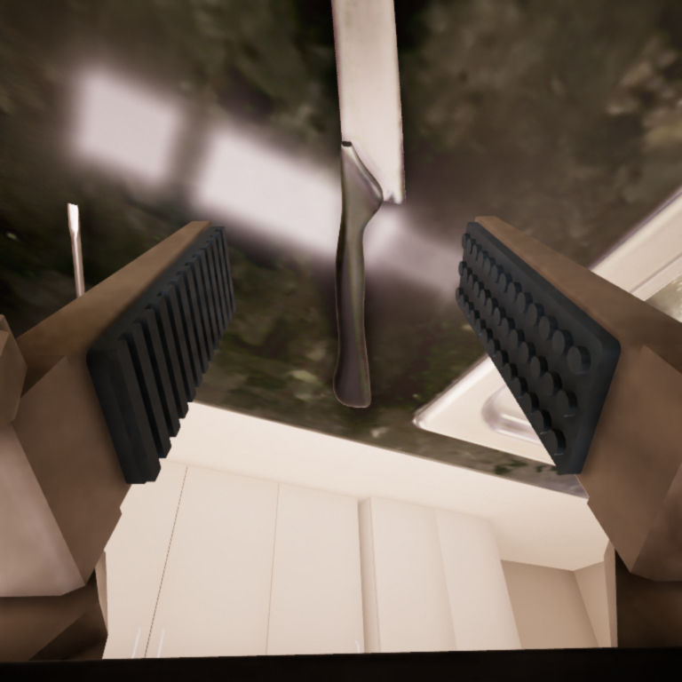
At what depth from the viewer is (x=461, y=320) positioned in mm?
197

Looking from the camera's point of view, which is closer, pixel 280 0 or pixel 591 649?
pixel 591 649

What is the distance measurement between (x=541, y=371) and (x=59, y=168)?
0.506ft

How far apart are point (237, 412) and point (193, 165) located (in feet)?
0.48

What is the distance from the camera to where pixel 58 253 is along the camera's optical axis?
166mm

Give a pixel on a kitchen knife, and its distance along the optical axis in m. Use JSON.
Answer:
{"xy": [370, 81], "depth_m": 0.122}

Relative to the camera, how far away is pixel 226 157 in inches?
5.52

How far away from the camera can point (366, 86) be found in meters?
0.12

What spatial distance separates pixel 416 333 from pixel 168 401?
155 mm

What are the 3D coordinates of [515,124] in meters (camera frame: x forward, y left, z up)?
(0.135, -0.053, 0.065)

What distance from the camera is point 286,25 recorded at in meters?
0.12

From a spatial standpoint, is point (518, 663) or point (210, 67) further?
point (210, 67)

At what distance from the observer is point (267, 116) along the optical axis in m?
0.13

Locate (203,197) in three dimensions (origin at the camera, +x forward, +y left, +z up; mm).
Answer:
(150, 46, 48)

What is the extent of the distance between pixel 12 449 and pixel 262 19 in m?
0.12

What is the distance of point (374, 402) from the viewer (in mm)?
245

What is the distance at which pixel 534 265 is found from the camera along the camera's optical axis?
0.07 metres

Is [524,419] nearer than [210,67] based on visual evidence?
No
